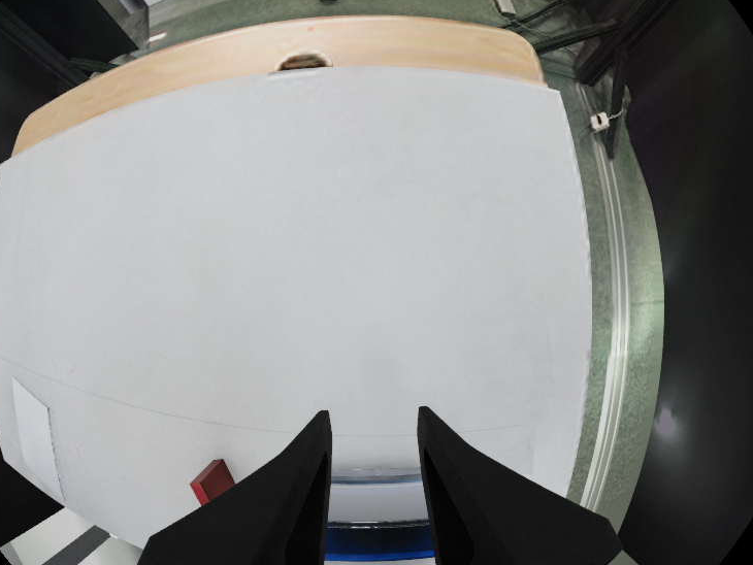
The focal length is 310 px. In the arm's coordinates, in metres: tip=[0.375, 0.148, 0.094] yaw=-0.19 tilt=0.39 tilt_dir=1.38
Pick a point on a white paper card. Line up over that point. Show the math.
White paper card: pixel (36, 410)
Going straight down, the gripper lands at: (371, 361)
Gap right in the picture ≈ -0.411 m
Gap up in the picture ≈ -0.090 m
Picture right, in the arm's axes = (cos(yaw), sin(yaw)) = (cos(-0.19), sin(-0.19)) = (0.982, -0.189)
Picture up, in the arm's axes = (-sin(yaw), cos(yaw)) = (0.189, 0.982)
Move = gap right × picture right + gap up × picture up = -0.411 × (0.982, -0.189) + (-0.090) × (0.189, 0.982) = (-0.421, -0.011) m
New position = tip + move = (0.375, 0.148) + (-0.421, -0.011) = (-0.046, 0.137) m
Length of the move = √((-0.421)² + (-0.011)²) = 0.421 m
Already lined up (within 0.02 m)? 0.421 ≥ 0.02, so no
